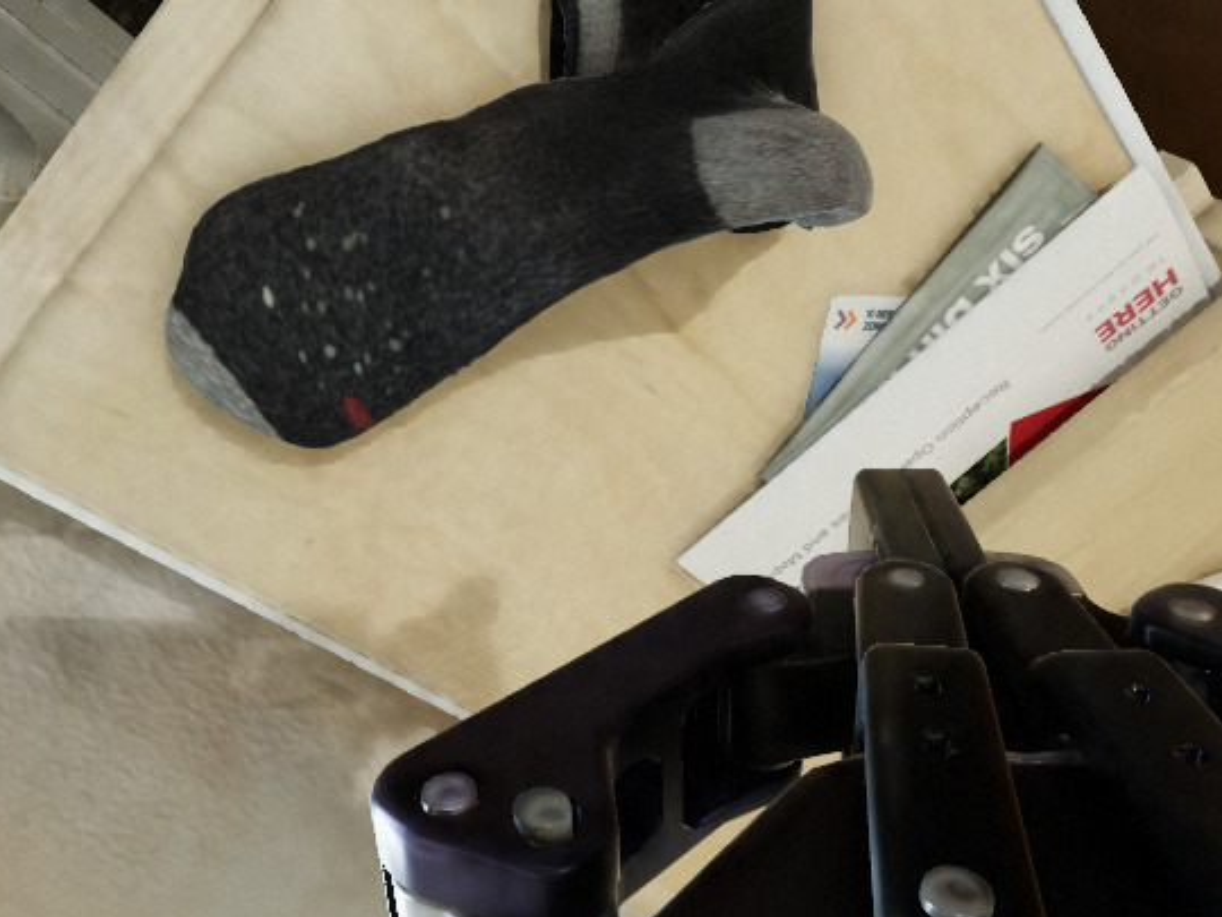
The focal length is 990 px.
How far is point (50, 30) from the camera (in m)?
0.61
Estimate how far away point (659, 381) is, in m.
0.36
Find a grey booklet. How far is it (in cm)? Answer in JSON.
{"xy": [974, 268], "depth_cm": 35.6}
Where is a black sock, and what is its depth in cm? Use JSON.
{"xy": [274, 306], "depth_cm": 28.4}
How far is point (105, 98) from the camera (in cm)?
27.2
